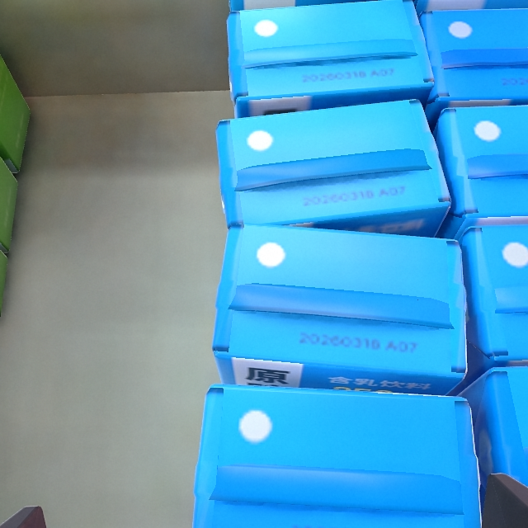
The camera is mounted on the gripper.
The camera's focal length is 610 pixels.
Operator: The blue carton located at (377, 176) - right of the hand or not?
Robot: yes
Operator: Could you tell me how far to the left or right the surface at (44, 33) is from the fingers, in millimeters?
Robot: left by 98 mm
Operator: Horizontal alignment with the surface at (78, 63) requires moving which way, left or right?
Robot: left
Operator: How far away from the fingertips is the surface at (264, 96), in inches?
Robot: roughly 5.0 in
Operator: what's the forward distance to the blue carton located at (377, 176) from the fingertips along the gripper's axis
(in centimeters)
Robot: roughly 8.6 cm
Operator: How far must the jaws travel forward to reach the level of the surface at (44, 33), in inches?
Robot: roughly 8.8 in
